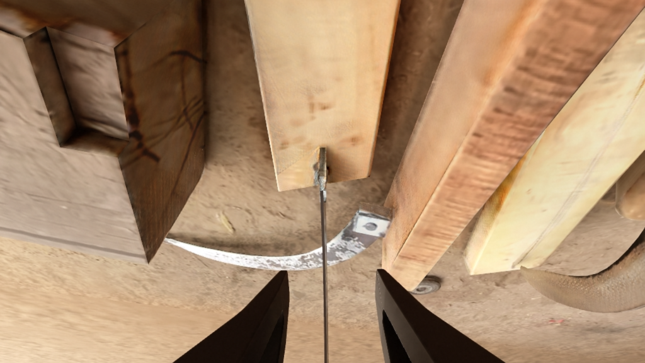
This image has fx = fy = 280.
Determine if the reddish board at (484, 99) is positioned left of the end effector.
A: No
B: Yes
A
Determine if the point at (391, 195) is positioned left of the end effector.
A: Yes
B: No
B
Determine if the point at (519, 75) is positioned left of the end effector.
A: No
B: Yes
A
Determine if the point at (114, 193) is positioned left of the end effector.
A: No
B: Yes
B
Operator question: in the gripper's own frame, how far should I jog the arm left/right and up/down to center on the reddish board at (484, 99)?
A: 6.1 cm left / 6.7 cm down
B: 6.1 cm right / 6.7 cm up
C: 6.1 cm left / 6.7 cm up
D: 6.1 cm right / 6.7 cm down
B
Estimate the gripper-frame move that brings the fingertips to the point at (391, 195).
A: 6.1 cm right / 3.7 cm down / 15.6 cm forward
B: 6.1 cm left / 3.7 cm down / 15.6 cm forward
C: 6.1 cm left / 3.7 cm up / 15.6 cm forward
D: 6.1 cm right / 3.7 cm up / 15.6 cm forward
A
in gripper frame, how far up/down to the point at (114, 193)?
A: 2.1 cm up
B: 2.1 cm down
A
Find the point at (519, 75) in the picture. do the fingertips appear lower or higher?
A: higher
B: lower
B
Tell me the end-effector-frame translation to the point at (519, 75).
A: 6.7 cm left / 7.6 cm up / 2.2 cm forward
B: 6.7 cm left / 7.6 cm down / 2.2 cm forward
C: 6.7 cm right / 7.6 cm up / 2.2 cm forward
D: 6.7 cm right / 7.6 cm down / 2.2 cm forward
C
